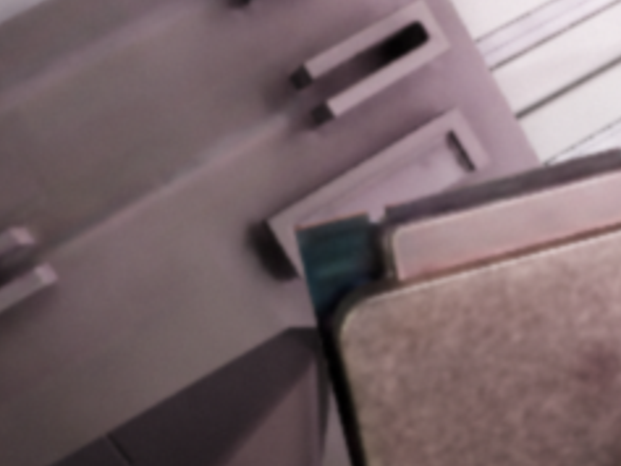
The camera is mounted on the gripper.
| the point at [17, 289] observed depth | 22.9 centimeters |
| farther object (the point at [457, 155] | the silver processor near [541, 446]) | the point at [457, 155] |
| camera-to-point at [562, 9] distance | 29.4 centimeters |
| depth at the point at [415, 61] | 24.2 centimeters |
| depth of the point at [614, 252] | 9.6 centimeters |
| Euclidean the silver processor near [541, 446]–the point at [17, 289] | 15.6 centimeters |
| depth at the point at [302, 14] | 26.2 centimeters |
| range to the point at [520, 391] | 9.8 centimeters |
